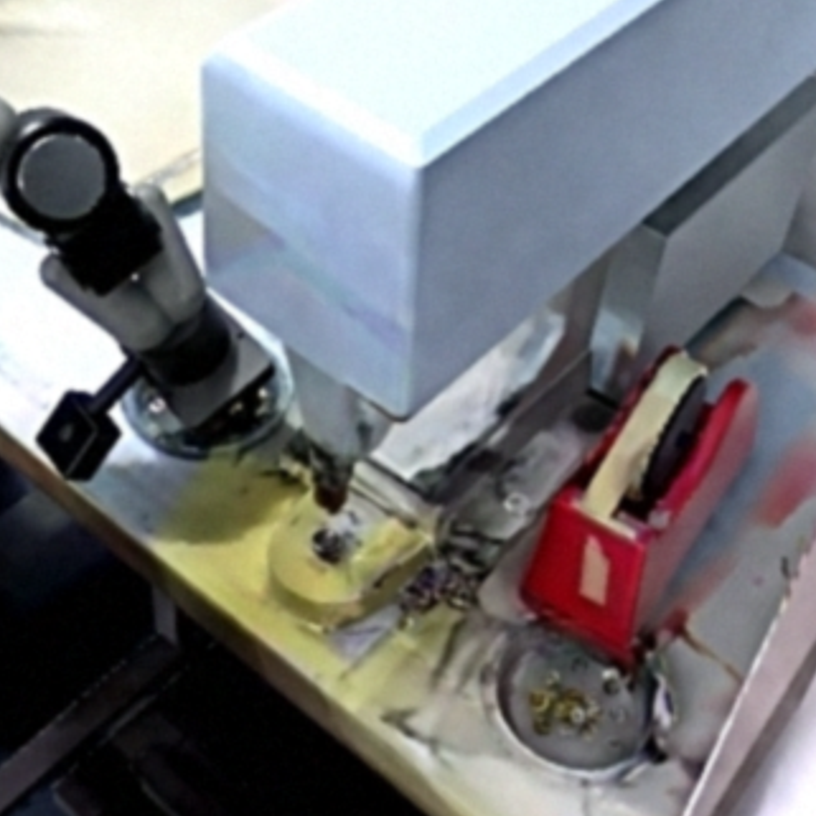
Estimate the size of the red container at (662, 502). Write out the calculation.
Physical size ≈ 16.2 cm
Edges: (567, 612), (706, 387)
Apparent size = √((706 - 567)² + (612 - 387)²) = 264 px
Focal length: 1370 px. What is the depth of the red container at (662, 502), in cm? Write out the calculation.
Distance = focal length · physical size / apparent size = 1370 · 16.2 / 264 = 84.1 cm
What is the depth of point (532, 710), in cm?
80.9
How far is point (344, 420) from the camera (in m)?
0.717
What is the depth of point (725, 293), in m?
1.013
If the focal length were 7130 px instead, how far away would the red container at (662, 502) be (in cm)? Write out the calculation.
Distance = focal length · physical size / apparent size = 7130 · 16.2 / 264 = 437.5 cm
